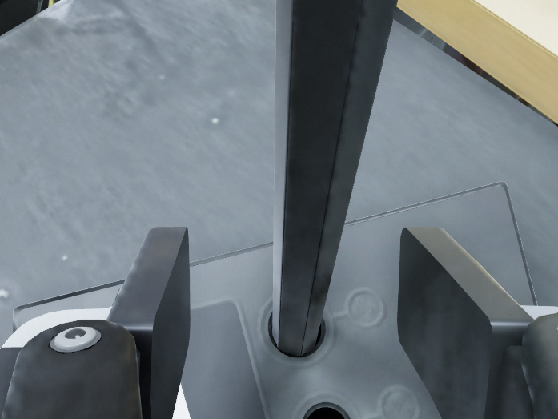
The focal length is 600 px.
Q: Give the fingertip-relative position of the spot at (36, 96), gripper frame. (Unit: cm) Roughly is fine. Positive means right and up and forward.
A: -9, 2, 13
Q: left or right of the jaws: the spot at (239, 305)
A: left
Q: I need the offset from my fingertips to the spot at (242, 107) along my own left/right, up/down and forward/back axes. (Unit: cm) Roughly is fine. Use signs: + is right and up and forward.
A: -1, 1, 13
Q: If the hand keeps moving straight where it points, how far until the fingertips are level with the spot at (239, 305), in cm? Roughly is fine.
A: 3
Q: In the hand cam, gripper up or down to aim squarely at the spot at (239, 305)?
A: down
